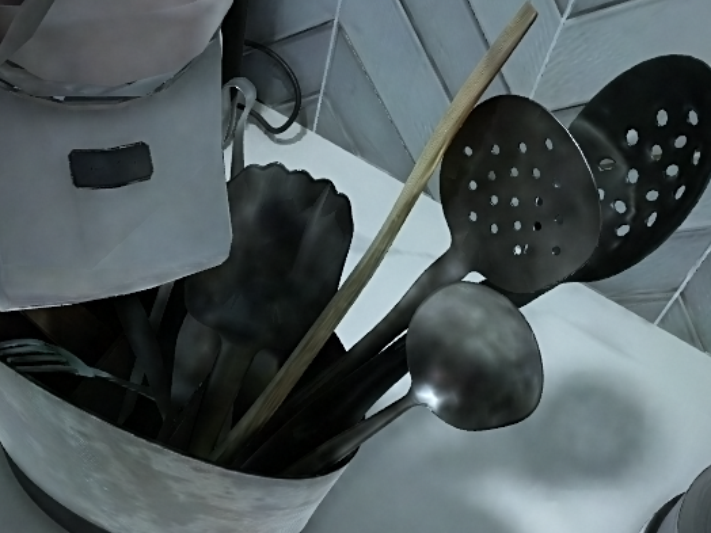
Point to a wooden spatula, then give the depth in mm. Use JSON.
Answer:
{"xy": [495, 58], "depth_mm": 355}

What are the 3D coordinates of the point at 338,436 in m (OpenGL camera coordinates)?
(-0.007, -0.074, -0.414)

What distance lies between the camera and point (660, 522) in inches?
22.30

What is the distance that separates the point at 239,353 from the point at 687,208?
0.220 m

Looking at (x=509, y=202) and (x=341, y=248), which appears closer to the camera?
(x=509, y=202)

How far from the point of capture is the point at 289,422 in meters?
0.451

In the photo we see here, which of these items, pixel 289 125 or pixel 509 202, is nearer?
pixel 509 202

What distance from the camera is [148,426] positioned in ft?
1.776

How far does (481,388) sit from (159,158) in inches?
7.50

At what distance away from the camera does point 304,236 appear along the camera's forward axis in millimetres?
433

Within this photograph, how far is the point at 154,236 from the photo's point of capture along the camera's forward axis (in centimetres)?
24.5

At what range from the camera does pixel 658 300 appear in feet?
2.204

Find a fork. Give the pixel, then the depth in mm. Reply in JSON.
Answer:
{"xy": [80, 368], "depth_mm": 428}

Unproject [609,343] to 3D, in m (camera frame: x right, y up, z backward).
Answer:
(0.181, -0.055, -0.669)

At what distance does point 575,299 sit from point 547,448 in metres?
0.132

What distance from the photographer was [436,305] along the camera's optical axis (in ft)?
1.249

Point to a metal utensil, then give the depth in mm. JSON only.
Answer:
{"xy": [457, 381], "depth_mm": 392}

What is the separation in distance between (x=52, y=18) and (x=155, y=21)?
2.3cm

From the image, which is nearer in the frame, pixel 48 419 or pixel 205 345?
pixel 48 419

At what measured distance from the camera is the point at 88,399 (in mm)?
473
